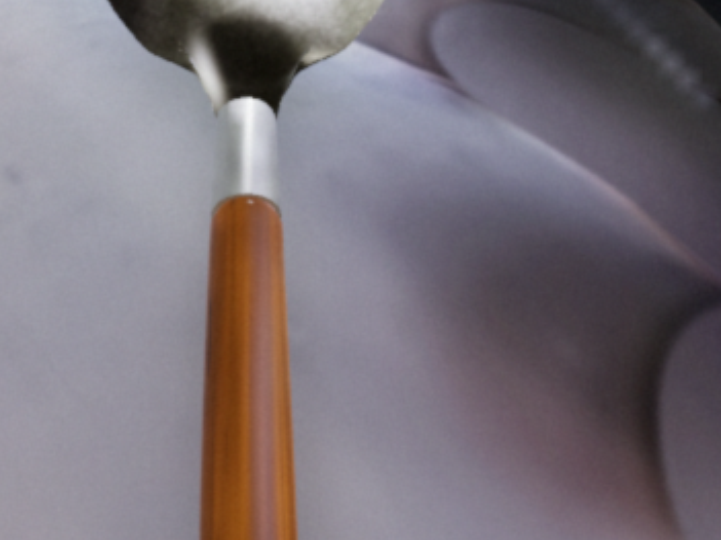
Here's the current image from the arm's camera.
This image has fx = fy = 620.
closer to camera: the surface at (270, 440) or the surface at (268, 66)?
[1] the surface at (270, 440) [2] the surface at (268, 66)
1
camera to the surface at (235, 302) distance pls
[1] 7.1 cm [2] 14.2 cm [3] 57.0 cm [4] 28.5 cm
2
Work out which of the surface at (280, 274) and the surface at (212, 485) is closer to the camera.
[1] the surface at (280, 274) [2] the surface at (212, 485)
2
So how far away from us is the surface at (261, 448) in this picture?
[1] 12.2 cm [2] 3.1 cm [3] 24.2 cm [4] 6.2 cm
1
